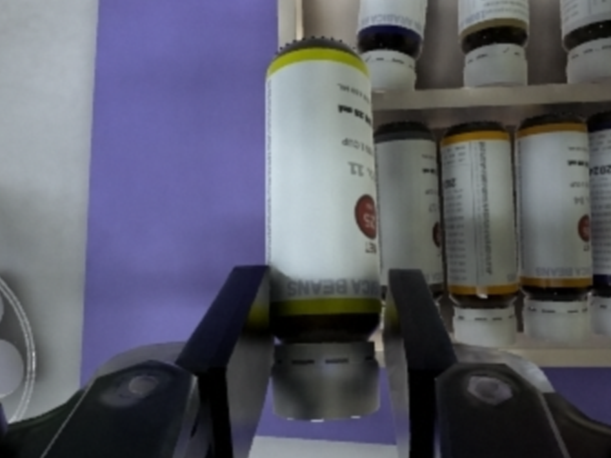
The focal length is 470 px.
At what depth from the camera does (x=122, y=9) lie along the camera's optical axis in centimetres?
19.8

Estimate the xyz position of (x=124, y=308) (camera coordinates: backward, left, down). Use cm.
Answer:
(-19.5, 7.1, 3.1)

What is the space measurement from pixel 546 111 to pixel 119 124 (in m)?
0.164

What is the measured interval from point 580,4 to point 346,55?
111mm

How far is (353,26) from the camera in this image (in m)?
0.185

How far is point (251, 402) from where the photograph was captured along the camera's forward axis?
78 mm

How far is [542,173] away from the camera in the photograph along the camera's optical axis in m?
0.154

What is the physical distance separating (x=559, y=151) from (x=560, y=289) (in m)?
0.046

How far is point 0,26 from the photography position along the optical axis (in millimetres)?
207

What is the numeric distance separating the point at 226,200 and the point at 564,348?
0.440ft

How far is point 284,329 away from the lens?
0.091 m

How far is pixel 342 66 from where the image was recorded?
0.099 meters

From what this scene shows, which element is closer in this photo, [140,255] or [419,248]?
[419,248]

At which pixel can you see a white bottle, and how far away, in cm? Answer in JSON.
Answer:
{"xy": [300, 106], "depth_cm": 9.7}

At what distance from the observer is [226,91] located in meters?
0.192

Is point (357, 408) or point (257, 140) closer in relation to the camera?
point (357, 408)

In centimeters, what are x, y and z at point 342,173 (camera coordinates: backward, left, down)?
(-9.4, -0.8, -1.1)

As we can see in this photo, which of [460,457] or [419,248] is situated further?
[419,248]
